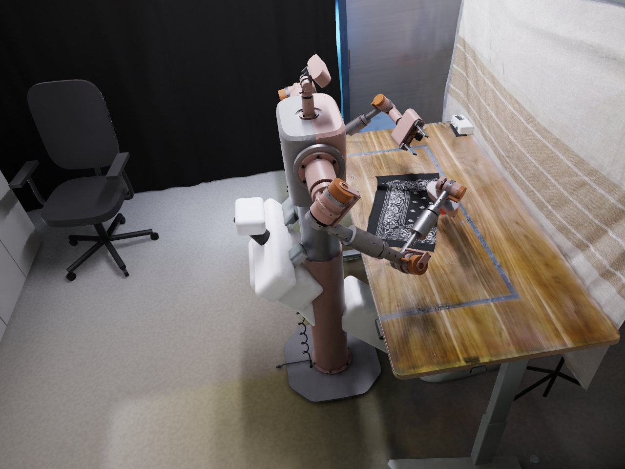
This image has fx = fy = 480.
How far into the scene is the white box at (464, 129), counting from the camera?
The white box at (464, 129) sits about 8.1 feet away.
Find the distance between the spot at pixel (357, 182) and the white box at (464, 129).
Somewhere around 2.2 feet.
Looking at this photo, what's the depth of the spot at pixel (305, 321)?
Depth: 9.0 feet.
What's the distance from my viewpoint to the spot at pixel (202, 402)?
7.9 feet or so.
